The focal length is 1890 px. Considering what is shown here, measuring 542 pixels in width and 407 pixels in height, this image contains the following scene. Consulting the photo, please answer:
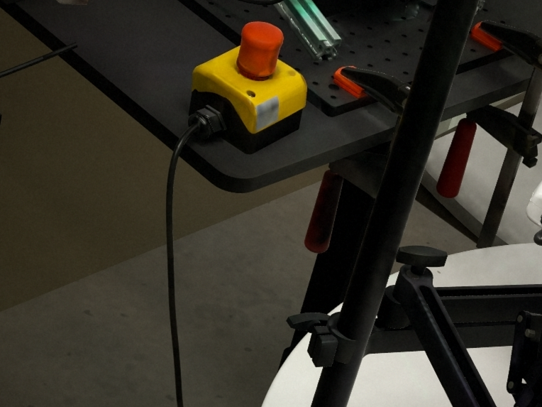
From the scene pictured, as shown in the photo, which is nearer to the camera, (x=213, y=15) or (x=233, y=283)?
(x=213, y=15)

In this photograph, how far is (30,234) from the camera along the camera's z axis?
290.0cm

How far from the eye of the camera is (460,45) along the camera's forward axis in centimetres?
127.9

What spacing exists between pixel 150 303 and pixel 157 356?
4.69 inches

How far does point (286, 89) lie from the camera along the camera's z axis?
5.559 ft

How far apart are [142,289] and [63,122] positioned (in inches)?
17.04

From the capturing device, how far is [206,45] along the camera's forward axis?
1.83 meters

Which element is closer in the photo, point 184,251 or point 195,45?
point 195,45

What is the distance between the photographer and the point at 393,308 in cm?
143.0

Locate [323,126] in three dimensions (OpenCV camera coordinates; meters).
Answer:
(0.049, -0.072, 1.756)

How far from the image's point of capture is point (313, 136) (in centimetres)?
173.9

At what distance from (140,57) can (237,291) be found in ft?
3.79

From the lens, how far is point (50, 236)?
2907mm

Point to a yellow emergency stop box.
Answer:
(242, 96)

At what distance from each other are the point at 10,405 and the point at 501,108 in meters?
0.82

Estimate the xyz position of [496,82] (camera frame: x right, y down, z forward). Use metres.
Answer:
(0.227, -0.122, 1.893)

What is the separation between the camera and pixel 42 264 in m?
2.85

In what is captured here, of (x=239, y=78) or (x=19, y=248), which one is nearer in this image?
(x=239, y=78)
